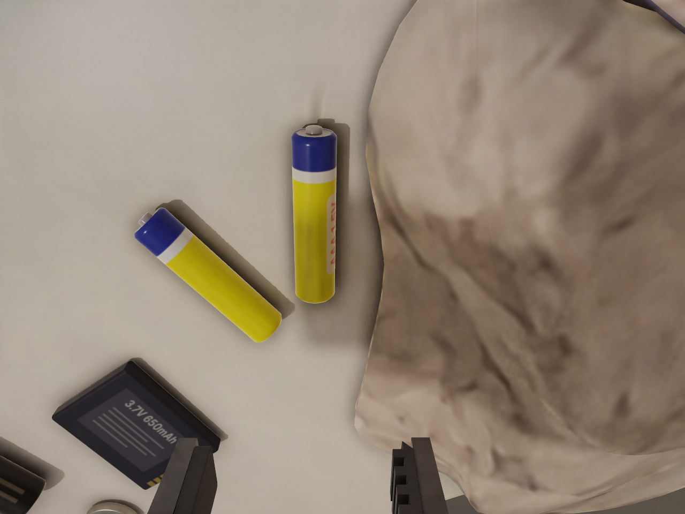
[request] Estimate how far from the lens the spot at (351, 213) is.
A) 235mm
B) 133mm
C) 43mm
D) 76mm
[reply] B
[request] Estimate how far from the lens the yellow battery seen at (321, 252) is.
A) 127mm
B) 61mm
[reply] A
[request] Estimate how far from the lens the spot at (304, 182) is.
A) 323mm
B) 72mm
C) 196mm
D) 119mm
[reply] D
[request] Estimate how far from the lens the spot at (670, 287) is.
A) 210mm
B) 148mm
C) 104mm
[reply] C
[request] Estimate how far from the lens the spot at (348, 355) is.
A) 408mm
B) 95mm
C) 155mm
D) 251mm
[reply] C
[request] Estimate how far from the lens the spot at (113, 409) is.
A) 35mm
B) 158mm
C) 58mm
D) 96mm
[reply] B
